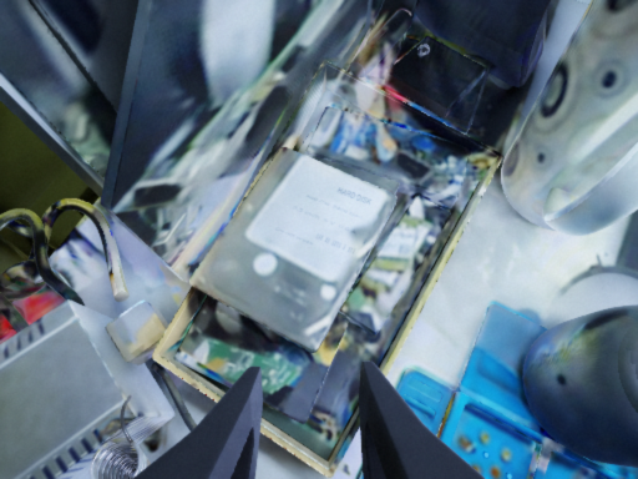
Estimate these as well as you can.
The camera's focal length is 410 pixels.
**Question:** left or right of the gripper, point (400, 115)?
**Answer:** Right

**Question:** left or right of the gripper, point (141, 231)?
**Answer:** Left

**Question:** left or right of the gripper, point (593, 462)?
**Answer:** Right

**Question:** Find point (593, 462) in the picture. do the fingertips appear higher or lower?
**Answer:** Higher

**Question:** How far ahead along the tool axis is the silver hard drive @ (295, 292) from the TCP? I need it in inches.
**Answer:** Approximately 3.0in

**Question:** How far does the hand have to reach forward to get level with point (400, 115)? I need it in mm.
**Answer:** Approximately 174mm

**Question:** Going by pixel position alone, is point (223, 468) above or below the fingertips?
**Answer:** Below

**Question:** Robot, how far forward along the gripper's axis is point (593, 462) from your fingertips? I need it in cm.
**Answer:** Approximately 4.4cm

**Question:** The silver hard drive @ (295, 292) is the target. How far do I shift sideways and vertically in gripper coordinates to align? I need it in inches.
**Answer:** 0.3in left / 0.8in down

